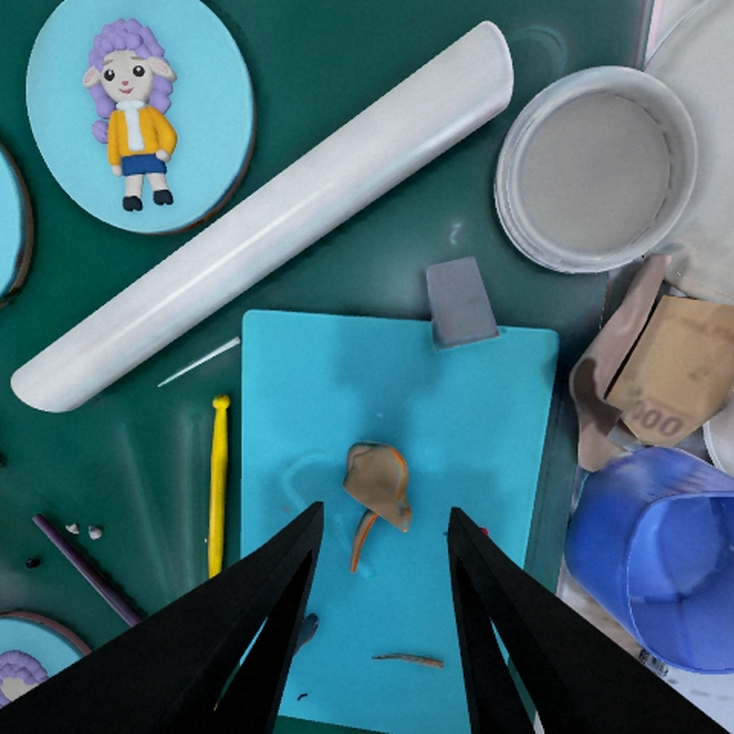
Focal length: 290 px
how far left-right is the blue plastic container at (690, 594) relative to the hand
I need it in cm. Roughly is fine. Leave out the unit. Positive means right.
+14
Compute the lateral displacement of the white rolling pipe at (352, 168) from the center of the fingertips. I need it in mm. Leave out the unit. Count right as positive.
-13
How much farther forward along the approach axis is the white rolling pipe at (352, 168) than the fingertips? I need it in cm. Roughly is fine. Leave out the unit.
3
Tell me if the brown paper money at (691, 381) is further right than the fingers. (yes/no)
Yes.
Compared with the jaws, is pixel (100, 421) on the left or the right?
left
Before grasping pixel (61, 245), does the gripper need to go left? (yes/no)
Yes.
